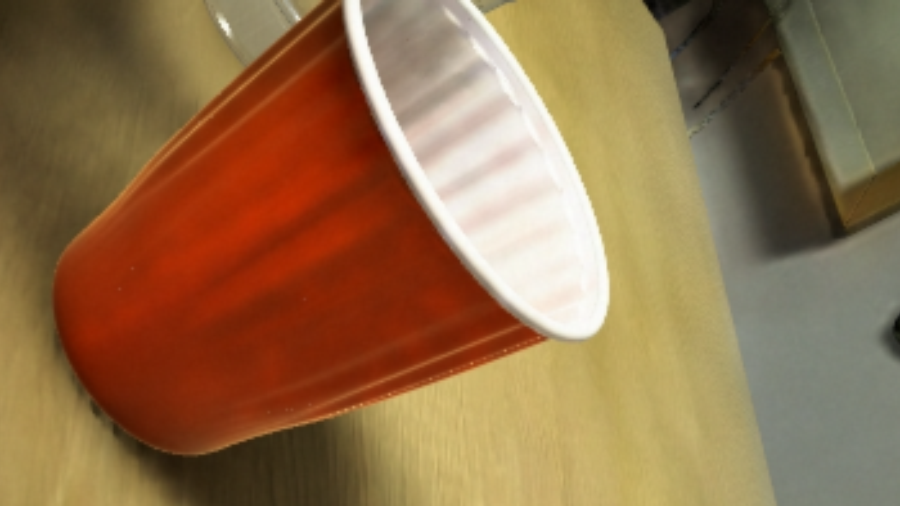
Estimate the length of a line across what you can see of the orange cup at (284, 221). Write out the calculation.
Physical size ≈ 13.2 cm
Endpoints: (51, 292), (560, 138)
Apparent size = √((560 − 51)² + (292 − 138)²) = 532 px
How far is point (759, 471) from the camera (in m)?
0.792
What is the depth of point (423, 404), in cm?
45.5
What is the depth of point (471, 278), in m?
0.263
